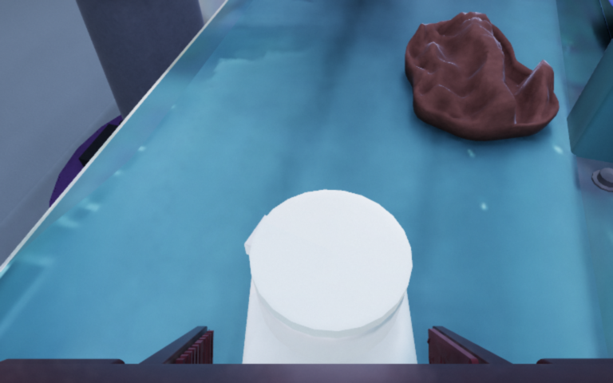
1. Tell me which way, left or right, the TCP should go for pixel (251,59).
Left.
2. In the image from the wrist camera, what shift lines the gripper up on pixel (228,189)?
5.4 centimetres left, 7.5 centimetres up.
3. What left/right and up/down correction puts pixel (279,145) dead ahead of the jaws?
2.4 centimetres left, 10.8 centimetres up.
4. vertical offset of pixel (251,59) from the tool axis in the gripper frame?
19.5 centimetres up.
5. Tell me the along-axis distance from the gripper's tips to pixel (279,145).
12.3 centimetres.
